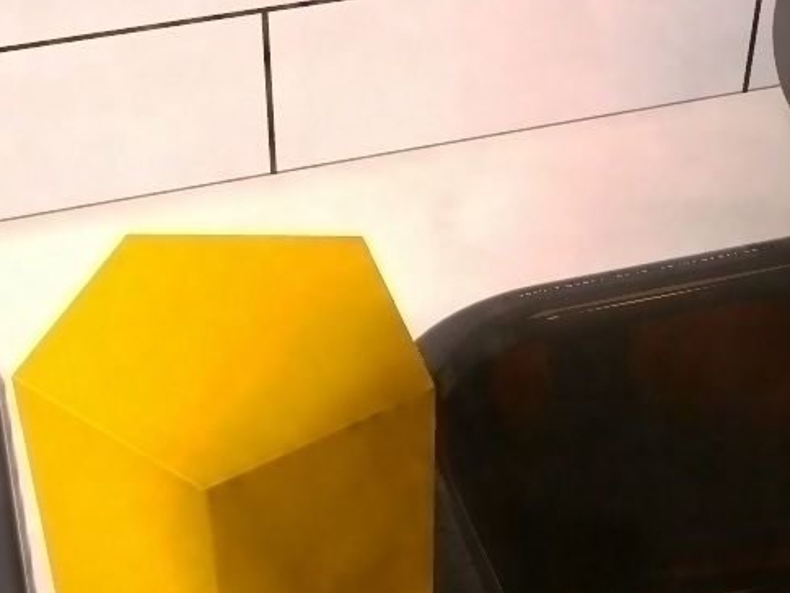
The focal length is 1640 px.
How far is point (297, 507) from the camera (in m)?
0.150
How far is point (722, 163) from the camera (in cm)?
31.3
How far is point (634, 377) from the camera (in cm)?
28.2
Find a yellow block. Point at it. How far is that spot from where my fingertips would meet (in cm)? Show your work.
Where the fingertips would meet: pixel (360, 523), depth ~ 10.1 cm
Yellow block: pixel (188, 393), depth ~ 15.2 cm
Forward = object depth - fingertip depth = 15.2 - 10.1 = 5.1 cm
Right of the fingertips ~ -1.4 cm
Down from the fingertips ~ -0.6 cm
Total distance = sqrt(forward**2 + right**2 + down**2) = sqrt(5.1**2 + (-1.4)**2 + (-0.6)**2) = 5.3 cm
